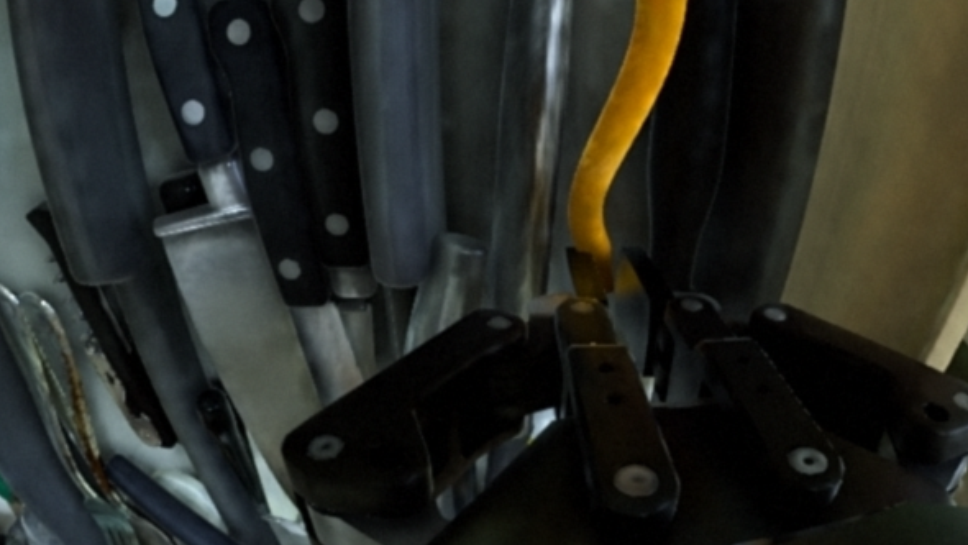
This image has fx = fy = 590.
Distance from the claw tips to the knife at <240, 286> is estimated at 12 cm.
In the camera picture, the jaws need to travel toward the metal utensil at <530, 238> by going up.
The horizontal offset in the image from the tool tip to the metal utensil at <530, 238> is 2 cm to the left.
